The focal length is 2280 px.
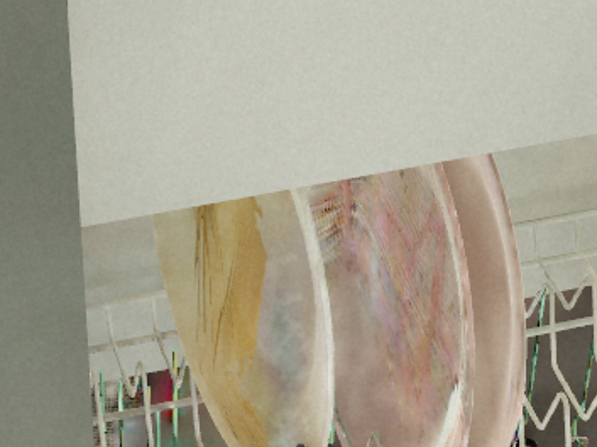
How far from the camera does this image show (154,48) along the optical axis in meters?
0.97

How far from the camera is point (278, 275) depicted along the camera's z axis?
1258 mm

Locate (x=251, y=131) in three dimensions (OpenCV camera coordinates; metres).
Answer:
(-0.021, -0.041, 1.021)

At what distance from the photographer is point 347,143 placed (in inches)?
41.08

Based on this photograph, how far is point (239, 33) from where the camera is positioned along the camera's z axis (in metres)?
0.98

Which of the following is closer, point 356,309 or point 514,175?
point 356,309

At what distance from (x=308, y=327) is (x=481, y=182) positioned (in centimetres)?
14.9

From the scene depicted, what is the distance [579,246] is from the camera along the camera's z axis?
1.57 metres

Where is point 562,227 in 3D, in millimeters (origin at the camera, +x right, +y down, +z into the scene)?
(183, 3, 1591)

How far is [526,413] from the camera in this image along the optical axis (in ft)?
5.49

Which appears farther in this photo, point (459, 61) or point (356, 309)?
point (356, 309)

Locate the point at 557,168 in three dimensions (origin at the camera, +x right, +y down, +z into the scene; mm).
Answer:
(176, -37, 1552)

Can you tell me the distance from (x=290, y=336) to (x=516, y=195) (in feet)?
1.12

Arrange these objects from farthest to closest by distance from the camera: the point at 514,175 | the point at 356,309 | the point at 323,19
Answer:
the point at 514,175 → the point at 356,309 → the point at 323,19

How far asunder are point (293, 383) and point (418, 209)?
5.28 inches

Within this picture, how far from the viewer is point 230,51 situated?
38.89 inches

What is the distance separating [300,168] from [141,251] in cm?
45.2

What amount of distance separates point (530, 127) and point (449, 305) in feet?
0.80

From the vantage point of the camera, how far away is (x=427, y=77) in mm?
1033

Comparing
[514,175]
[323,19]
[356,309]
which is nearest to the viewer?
[323,19]

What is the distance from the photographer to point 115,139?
1.00m

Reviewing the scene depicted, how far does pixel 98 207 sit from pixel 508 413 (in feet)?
1.13

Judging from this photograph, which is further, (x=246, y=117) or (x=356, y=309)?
(x=356, y=309)
